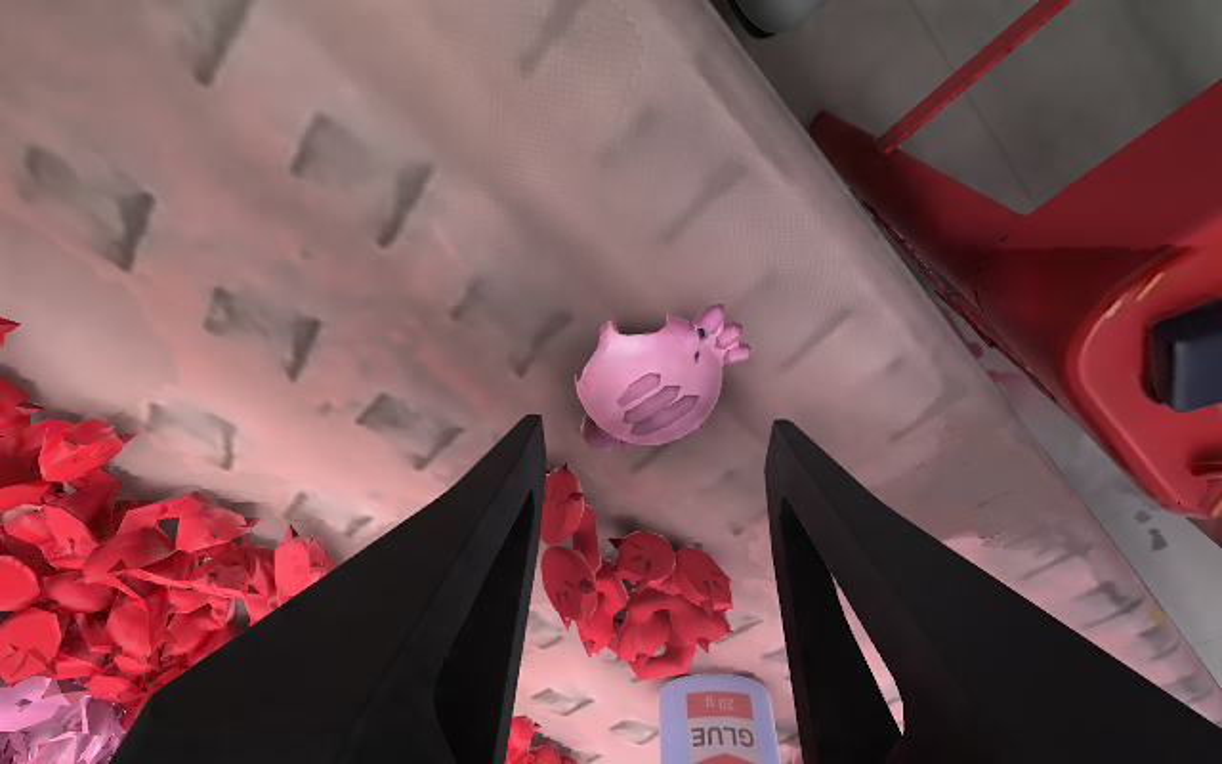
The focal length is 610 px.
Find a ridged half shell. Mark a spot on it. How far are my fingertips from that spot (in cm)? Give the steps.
Where the fingertips would meet: pixel (655, 439), depth ~ 12.2 cm
Ridged half shell: pixel (684, 373), depth ~ 10.9 cm
Forward = object depth - fingertip depth = 10.9 - 12.2 = -1.3 cm
Right of the fingertips ~ 0.4 cm
Down from the fingertips ~ -1.3 cm
Distance = sqrt(forward**2 + right**2 + down**2) = sqrt((-1.3)**2 + 0.4**2 + (-1.3)**2) = 1.9 cm
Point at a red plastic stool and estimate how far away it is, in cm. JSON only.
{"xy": [1116, 233], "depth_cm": 39.7}
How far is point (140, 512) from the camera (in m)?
0.143
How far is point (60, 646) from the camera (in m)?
0.154
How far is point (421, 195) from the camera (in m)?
0.101
